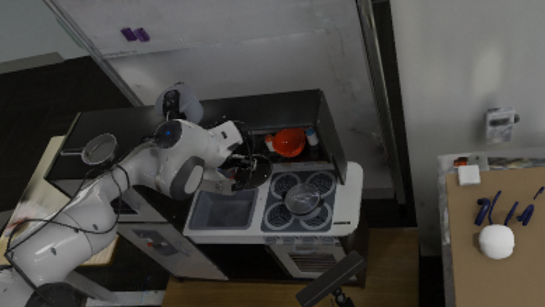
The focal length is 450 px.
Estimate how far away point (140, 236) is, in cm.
168.9
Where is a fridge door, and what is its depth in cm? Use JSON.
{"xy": [187, 261], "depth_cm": 191.3}
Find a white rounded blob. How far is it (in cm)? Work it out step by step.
Position in the image: (502, 241)
Endpoints: (479, 241), (513, 241)
Size in the image = 513 - 479 = 34 px
True size ≈ 5.9 cm
Depth = focal length · true size / size in the image = 450 · 5.9 / 34 = 78.1 cm
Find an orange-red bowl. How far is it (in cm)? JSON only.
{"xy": [282, 140], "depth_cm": 147.2}
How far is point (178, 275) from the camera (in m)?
2.099
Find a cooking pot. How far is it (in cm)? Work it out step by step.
Position in the image: (306, 209)
Endpoints: (288, 210), (319, 192)
Size in the image = √((319 - 288)² + (210 - 192)²) = 36 px
True size ≈ 12.4 cm
Depth = focal length · true size / size in the image = 450 · 12.4 / 36 = 155.0 cm
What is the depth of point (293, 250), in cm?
165.3
